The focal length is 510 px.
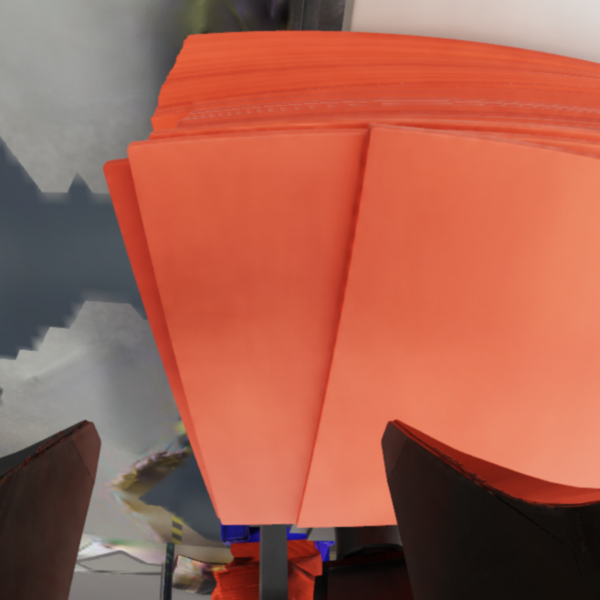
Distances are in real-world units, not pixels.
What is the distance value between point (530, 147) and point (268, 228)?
76mm

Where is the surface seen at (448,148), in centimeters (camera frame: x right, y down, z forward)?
(3.9, -3.9, 12.3)

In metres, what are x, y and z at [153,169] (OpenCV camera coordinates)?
(-0.038, -0.035, 0.127)

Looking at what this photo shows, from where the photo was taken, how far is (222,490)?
24.2 cm

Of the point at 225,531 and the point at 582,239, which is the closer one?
the point at 582,239

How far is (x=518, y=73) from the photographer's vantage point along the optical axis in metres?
0.250

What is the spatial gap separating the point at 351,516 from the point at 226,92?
23.5cm

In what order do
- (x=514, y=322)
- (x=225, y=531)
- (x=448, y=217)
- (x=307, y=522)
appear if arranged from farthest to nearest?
(x=225, y=531), (x=307, y=522), (x=514, y=322), (x=448, y=217)

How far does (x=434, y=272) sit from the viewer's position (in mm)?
150

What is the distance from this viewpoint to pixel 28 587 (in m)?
0.086

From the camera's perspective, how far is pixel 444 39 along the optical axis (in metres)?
0.272

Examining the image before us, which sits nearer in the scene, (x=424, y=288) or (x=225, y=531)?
(x=424, y=288)

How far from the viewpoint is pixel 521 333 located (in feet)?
0.560

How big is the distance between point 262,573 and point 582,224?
3.181ft

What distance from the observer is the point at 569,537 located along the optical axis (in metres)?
0.058

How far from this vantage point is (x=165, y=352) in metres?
0.184

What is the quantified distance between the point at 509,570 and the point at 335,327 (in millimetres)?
106
